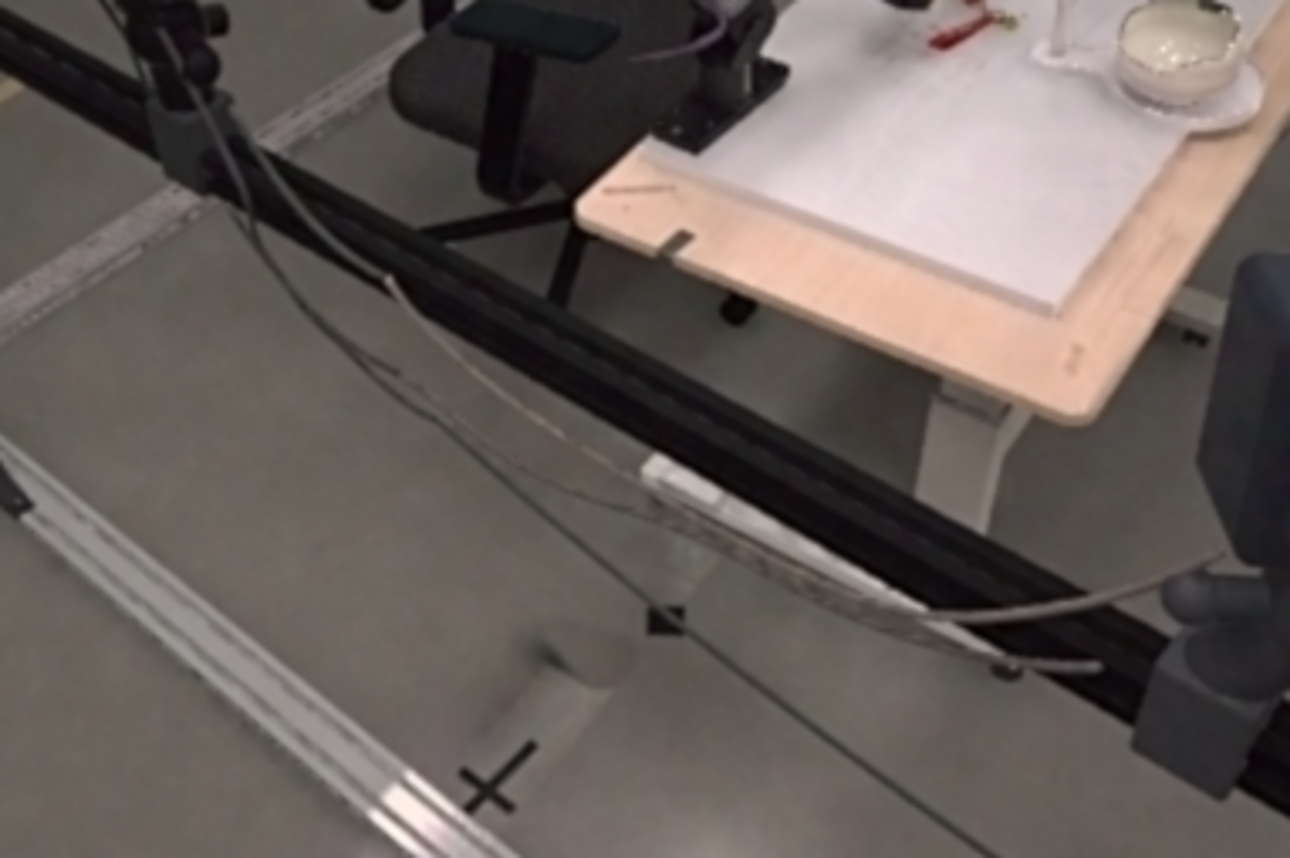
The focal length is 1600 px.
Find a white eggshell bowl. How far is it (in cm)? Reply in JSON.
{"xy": [1190, 32], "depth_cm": 185.9}
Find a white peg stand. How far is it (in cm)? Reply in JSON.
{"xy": [1078, 62], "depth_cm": 189.7}
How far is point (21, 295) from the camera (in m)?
2.682
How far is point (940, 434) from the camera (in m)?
1.819
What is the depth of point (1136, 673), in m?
0.851
